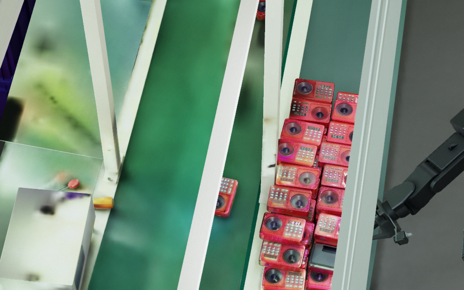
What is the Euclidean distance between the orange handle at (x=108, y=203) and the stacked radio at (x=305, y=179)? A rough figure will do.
approx. 2 ft
